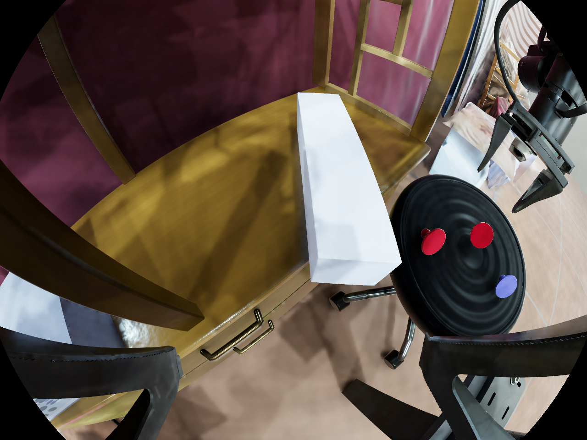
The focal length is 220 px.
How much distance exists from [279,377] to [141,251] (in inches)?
17.26

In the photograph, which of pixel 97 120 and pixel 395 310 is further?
pixel 395 310

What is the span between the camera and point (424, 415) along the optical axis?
0.468ft

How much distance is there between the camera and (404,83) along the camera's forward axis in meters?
0.624

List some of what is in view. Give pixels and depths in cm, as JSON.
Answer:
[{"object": "purple knobbed disc", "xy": [501, 288], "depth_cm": 21.2}, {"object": "white box", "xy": [330, 162], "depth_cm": 18.0}]

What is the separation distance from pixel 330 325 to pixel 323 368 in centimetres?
11.5

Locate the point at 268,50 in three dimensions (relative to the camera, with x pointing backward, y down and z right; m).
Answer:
(-0.303, -0.300, -0.044)

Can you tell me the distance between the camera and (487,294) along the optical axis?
0.233 meters

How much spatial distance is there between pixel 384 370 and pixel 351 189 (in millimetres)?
519

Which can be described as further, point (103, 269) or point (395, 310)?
point (395, 310)

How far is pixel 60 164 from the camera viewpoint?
18.2 centimetres

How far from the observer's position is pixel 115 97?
0.625 ft

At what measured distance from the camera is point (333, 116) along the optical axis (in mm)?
219

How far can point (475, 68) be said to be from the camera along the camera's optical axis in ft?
2.334

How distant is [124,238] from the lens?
7.99 inches

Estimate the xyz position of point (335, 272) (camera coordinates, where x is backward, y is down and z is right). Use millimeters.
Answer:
(-155, 38, 31)

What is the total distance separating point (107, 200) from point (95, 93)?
0.502 ft

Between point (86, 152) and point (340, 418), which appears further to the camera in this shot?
point (340, 418)
